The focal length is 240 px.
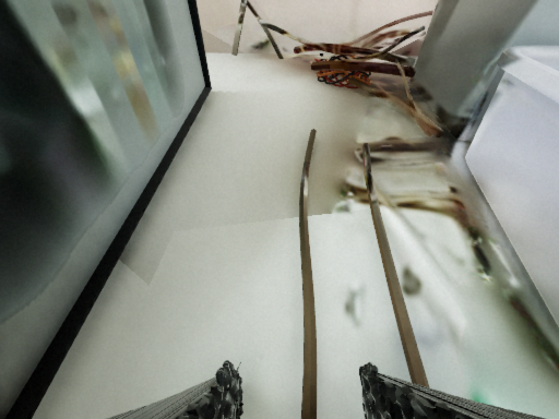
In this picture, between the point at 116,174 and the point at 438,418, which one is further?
the point at 116,174

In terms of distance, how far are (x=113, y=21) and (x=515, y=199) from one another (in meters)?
0.203

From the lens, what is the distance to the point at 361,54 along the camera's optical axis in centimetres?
27.1

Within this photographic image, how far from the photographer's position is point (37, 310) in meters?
0.075

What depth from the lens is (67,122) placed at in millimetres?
87

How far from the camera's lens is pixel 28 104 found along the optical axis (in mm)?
74

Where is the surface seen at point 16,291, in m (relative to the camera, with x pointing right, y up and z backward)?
(-0.075, -0.024, -0.070)

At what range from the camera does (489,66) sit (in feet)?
0.520

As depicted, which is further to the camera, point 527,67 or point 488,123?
point 488,123

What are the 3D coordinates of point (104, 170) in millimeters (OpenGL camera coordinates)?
(-76, 17, -105)

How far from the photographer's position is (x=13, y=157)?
6.9 cm

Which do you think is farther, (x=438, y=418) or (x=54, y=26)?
(x=54, y=26)

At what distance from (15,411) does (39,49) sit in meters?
0.107

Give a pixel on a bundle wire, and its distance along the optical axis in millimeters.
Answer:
(380, 94), 237 millimeters

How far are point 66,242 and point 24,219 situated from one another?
16 millimetres

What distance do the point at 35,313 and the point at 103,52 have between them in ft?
0.343

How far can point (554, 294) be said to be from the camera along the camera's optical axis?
89 mm

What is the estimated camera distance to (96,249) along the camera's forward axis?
0.100 meters
